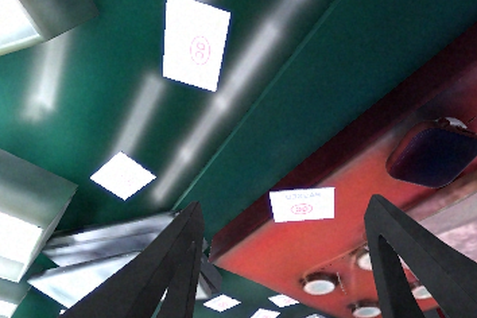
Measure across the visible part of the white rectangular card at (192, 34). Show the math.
Actual size ~ 4.6 cm
Edge pixels: (184, 81), (199, 1)
Size in the image = sqrt((199 - 184)**2 + (81 - 1)**2) = 81 px
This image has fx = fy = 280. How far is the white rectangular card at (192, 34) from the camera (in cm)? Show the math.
Depth = focal length * actual size / size in the image = 280 * 4.6 / 81 = 15.9 cm
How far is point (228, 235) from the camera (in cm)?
26.0
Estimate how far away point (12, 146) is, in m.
0.21
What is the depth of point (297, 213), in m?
0.21
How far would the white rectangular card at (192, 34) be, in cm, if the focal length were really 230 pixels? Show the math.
Depth = focal length * actual size / size in the image = 230 * 4.6 / 81 = 13.1 cm
